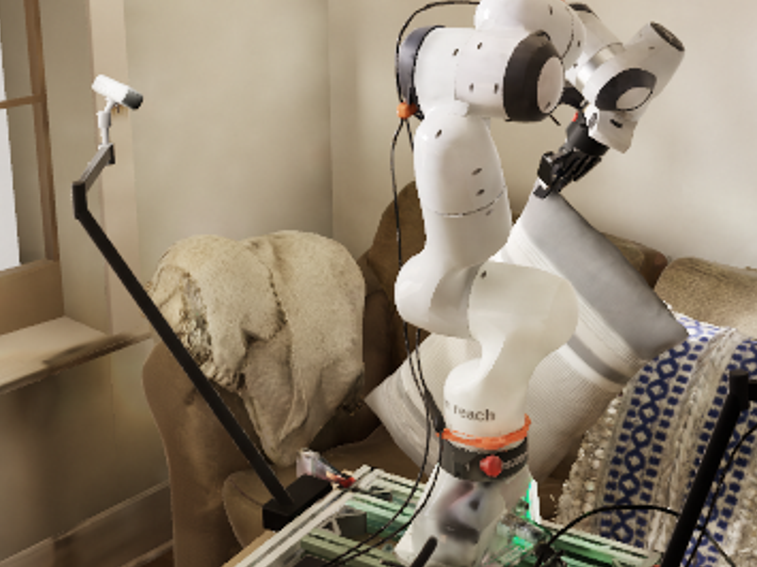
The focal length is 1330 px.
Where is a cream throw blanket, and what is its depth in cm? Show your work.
Pixel: (282, 318)
Opposite edges: (216, 234), (353, 413)
Apparent span = sqrt((353 - 216)^2 + (413 - 234)^2) = 225 px
Real span: about 47.4 cm
Depth = focal length * real span / apparent span = 1330 * 47.4 / 225 = 280.2 cm
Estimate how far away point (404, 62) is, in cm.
168.3
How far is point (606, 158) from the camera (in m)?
2.93
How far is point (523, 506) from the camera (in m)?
1.79
